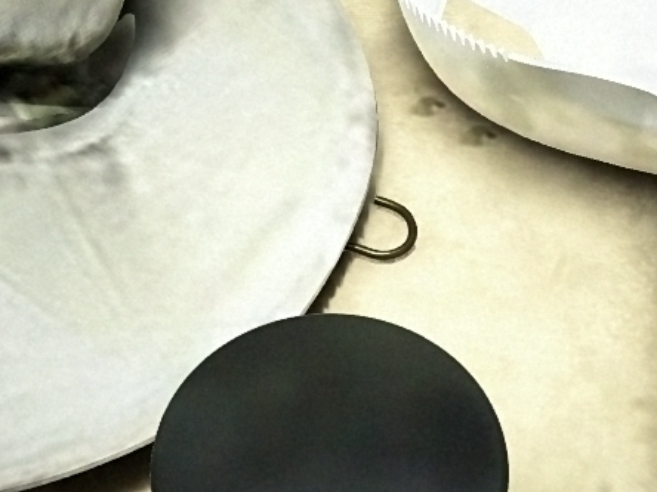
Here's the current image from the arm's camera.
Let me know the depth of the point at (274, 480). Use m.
0.135 m
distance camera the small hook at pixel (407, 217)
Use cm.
31.4 cm
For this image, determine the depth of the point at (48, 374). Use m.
0.240 m
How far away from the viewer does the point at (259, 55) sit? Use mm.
334 mm
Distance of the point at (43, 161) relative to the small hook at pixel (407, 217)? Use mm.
111 mm
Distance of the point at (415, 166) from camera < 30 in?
Yes
